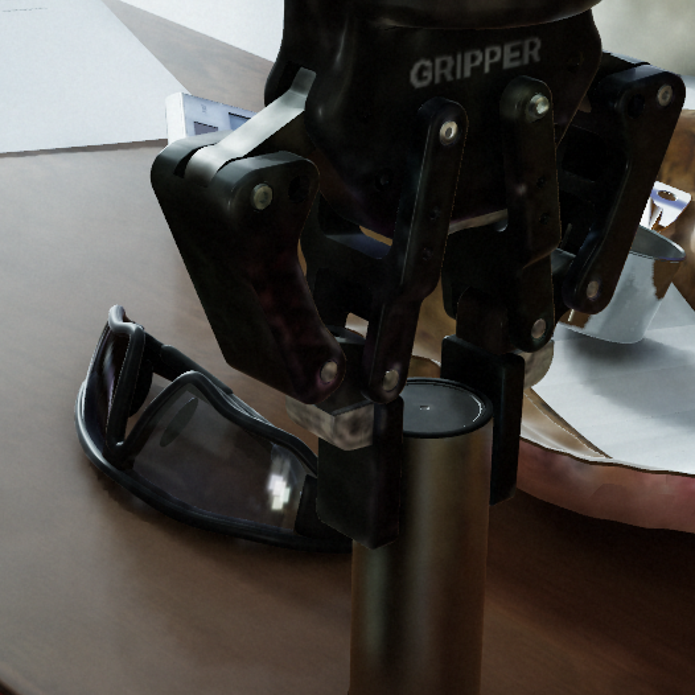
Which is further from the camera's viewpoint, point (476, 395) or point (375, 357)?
point (476, 395)

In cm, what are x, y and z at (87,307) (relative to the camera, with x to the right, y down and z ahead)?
(-9.0, -1.4, 79.7)

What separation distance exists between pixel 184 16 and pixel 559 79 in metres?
0.630

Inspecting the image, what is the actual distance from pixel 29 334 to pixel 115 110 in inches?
9.01

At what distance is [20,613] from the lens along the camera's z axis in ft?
2.010

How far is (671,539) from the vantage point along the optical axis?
67.1 centimetres

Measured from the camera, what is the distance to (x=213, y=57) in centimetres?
106.0

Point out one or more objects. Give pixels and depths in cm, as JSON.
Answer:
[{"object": "dark glasses", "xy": [225, 475], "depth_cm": 65.0}]

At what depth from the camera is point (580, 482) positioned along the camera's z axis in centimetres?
61.4

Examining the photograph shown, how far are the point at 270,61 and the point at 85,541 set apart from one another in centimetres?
45.2

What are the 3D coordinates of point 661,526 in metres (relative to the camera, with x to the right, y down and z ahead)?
(0.087, 0.050, 0.636)

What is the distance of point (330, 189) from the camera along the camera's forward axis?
19.32 inches

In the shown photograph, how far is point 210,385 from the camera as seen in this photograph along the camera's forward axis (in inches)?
25.78

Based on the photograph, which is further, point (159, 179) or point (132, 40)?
point (132, 40)

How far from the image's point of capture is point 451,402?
1.748ft

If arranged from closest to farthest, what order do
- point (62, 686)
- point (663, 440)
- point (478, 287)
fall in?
point (478, 287) < point (62, 686) < point (663, 440)

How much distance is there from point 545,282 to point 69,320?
29.8 centimetres

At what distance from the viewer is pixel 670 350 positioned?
0.760 m
